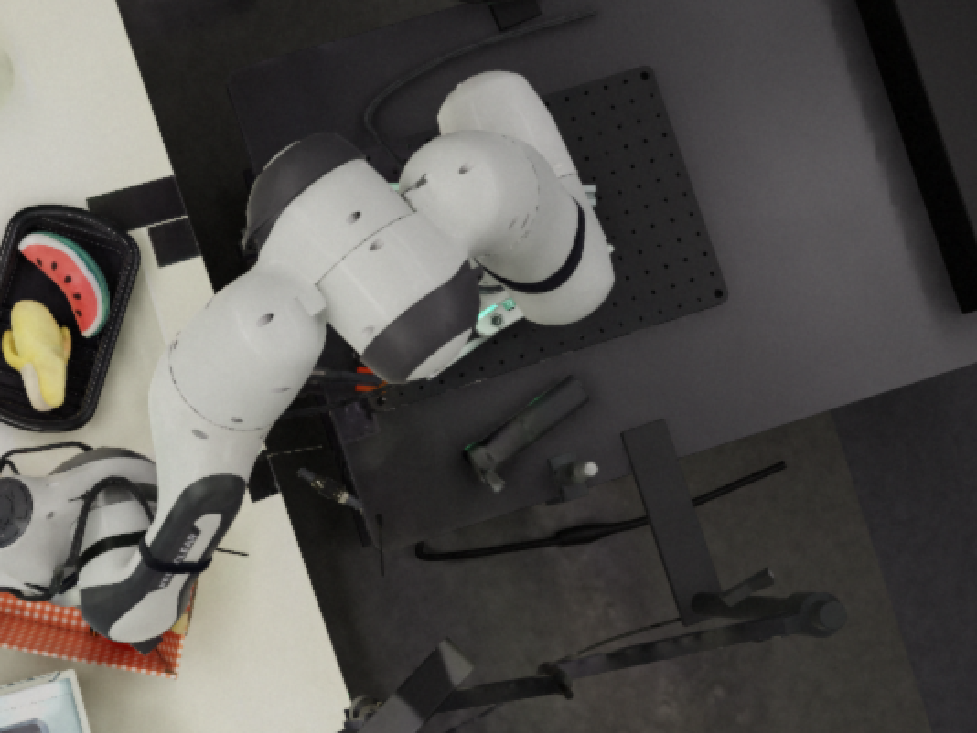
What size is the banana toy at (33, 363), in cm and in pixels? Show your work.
True span ≈ 10.3 cm
Edge pixels: (29, 396), (42, 305)
Span in pixels = sqrt((42 - 29)^2 + (396 - 305)^2) = 92 px
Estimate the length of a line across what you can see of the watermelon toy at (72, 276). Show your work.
True span ≈ 12.5 cm
Edge pixels: (39, 232), (106, 321)
Span in pixels = sqrt((106 - 39)^2 + (321 - 232)^2) = 111 px
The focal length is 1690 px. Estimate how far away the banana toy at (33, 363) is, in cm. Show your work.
Distance from the camera = focal length * true span / span in pixels = 1690 * 10.3 / 92 = 189.2 cm
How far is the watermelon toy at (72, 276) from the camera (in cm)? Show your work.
Distance from the camera = focal length * true span / span in pixels = 1690 * 12.5 / 111 = 190.3 cm
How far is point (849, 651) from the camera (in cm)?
281.7
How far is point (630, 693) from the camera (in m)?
2.766
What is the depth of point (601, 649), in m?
2.767
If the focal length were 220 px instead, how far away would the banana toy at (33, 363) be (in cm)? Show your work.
Distance from the camera = focal length * true span / span in pixels = 220 * 10.3 / 92 = 24.6 cm
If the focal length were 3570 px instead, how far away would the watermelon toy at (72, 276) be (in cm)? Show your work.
Distance from the camera = focal length * true span / span in pixels = 3570 * 12.5 / 111 = 402.0 cm
